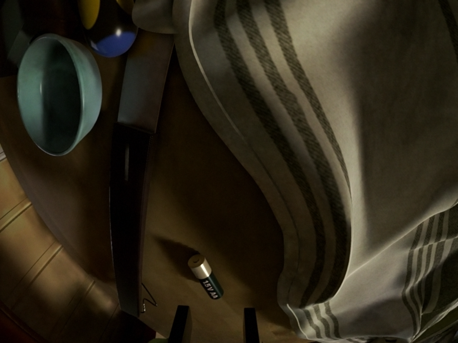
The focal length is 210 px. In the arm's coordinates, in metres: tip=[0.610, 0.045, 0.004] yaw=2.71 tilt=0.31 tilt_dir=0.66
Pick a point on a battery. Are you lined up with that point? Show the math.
Battery: pixel (214, 290)
Spot straight below the gripper: (228, 258)
Offset right in the picture ~ -0.011 m
Offset up in the picture ~ -0.031 m
Picture right, in the arm's axes = (cos(yaw), sin(yaw)) = (cos(2.71), sin(2.71)) = (-0.908, 0.418)
Picture up, in the arm's axes = (-sin(yaw), cos(yaw)) = (-0.418, -0.908)
Move = offset right * picture right + offset up * picture up = -0.011 * (-0.908, 0.418) + (-0.031) * (-0.418, -0.908) = (0.023, 0.024) m
Target = tip + move = (0.610, 0.045) + (0.023, 0.024) = (0.633, 0.069) m
Distance to move = sqrt(0.023**2 + 0.024**2) = 0.033 m
Lined up (within 0.02 m)? 0.033 >= 0.02, so no
